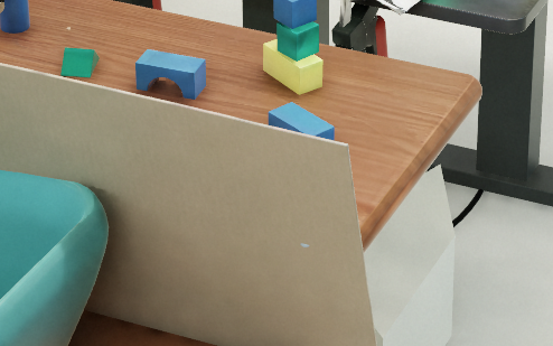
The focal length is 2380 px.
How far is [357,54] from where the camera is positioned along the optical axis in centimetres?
232.0

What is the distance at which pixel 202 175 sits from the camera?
197.5 centimetres

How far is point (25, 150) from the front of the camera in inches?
80.86

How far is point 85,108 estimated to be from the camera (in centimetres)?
197.8

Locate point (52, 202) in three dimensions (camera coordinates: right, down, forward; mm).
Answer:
(-195, 25, 2072)

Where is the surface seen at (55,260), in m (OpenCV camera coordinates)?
(-0.182, 0.072, 1.962)

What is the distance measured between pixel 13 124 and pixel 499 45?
4.764 feet

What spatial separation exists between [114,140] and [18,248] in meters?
0.18

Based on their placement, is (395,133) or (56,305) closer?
(56,305)

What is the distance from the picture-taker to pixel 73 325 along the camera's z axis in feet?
6.75

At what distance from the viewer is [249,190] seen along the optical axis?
77.31 inches

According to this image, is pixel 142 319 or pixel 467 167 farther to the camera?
pixel 467 167

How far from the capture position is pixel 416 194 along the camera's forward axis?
10.504 feet

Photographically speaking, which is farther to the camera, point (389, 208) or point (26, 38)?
point (26, 38)

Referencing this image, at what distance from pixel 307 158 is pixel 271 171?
43mm

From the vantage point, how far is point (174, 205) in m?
2.02

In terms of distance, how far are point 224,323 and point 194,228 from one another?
0.12m
